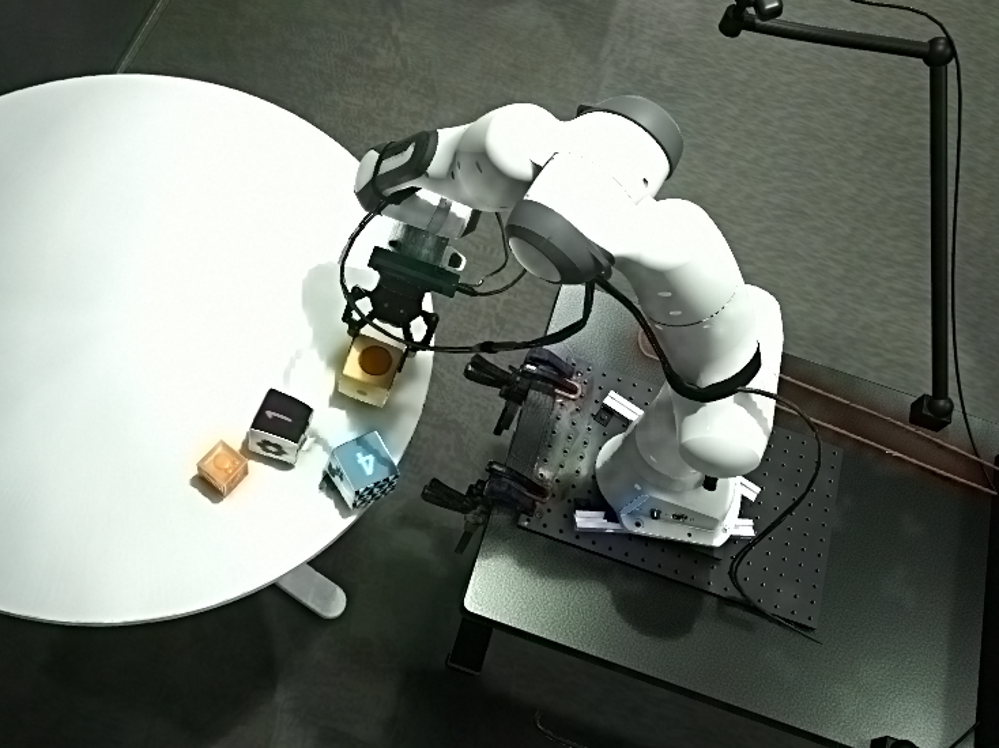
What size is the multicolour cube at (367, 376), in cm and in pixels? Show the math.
Physical size ≈ 9.8 cm
Opposite edges: (359, 399), (381, 341)
Apparent size = √((381 - 359)² + (399 - 341)²) = 62 px
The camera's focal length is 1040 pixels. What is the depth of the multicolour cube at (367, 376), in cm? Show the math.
Distance = focal length × physical size / apparent size = 1040 × 9.8 / 62 = 164.4 cm
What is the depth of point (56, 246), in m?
1.711
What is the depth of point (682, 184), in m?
2.881
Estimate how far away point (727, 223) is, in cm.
283.5
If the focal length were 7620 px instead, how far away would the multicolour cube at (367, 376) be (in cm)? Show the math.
Distance = focal length × physical size / apparent size = 7620 × 9.8 / 62 = 1204.5 cm
